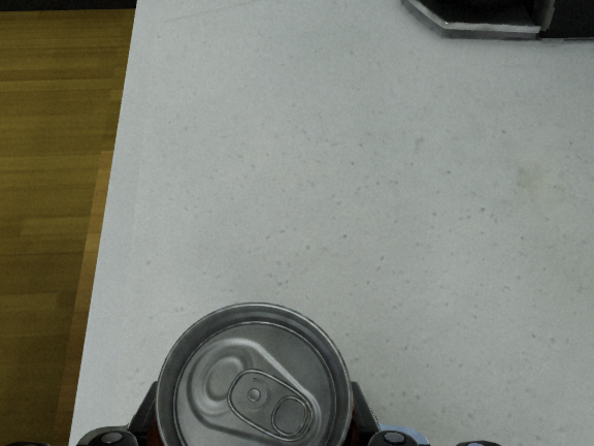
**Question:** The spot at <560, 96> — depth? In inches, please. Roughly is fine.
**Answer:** Roughly 16 in.

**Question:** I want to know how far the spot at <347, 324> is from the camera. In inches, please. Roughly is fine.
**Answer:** It's about 11 in away.

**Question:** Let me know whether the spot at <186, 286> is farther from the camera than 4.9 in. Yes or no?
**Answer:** Yes

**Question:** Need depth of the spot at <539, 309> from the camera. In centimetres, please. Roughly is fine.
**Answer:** It's 31 cm away.

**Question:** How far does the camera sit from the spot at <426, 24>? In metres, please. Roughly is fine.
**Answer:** 0.47 m from the camera.

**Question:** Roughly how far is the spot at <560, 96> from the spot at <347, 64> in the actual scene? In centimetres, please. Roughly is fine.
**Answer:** The distance is about 17 cm.

